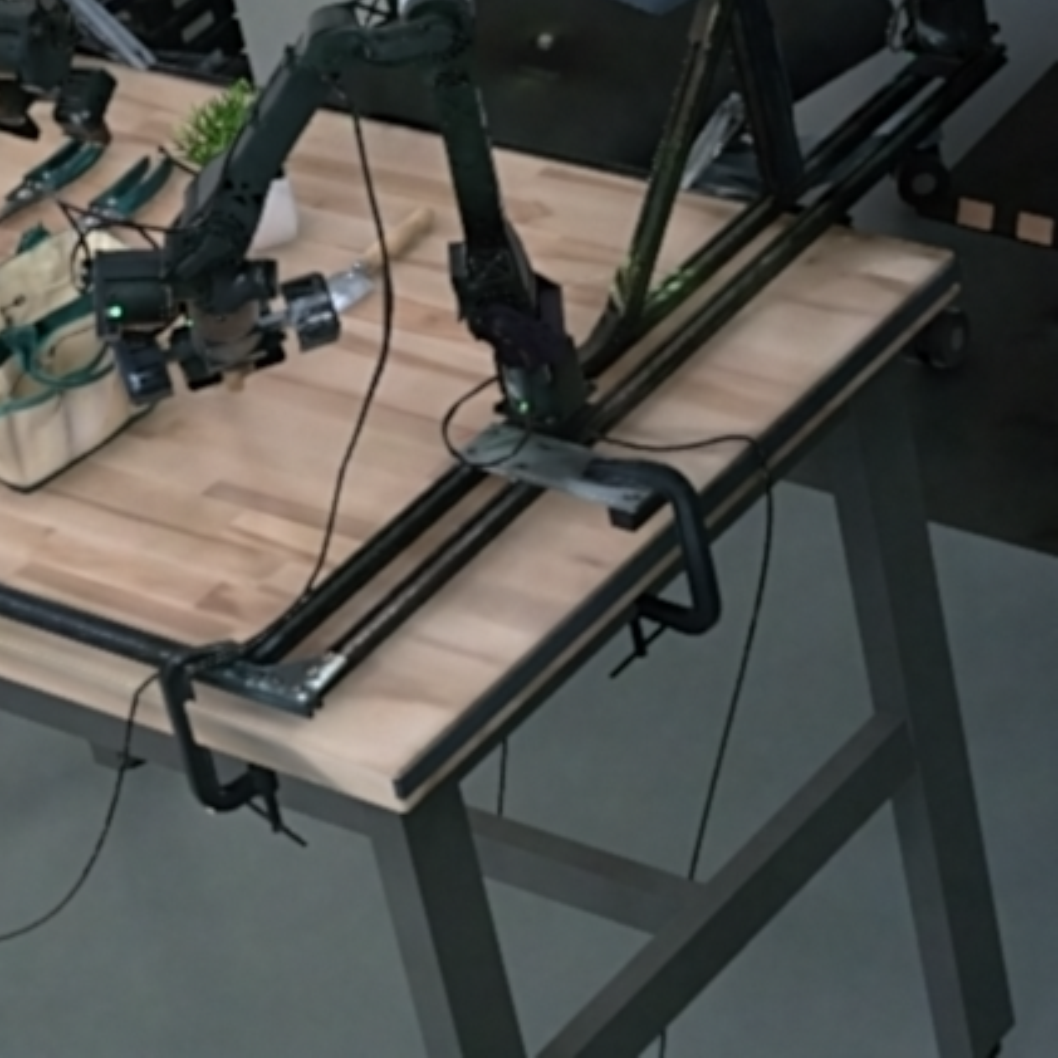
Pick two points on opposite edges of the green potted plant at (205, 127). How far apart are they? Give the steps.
Real size ≈ 7.5 cm
Edges: (180, 150), (243, 94)
Size in pixels = √((243 − 180)² + (150 − 94)²) = 84 px
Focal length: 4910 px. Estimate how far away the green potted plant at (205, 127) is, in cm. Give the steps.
Depth = focal length × real size ÷ size in pixels = 4910 × 7.5 ÷ 84 = 438.4 cm
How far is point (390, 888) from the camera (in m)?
3.85
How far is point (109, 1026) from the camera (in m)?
4.92
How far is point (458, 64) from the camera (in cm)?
378.0
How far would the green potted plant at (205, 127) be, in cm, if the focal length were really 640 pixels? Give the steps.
Depth = focal length × real size ÷ size in pixels = 640 × 7.5 ÷ 84 = 57.1 cm
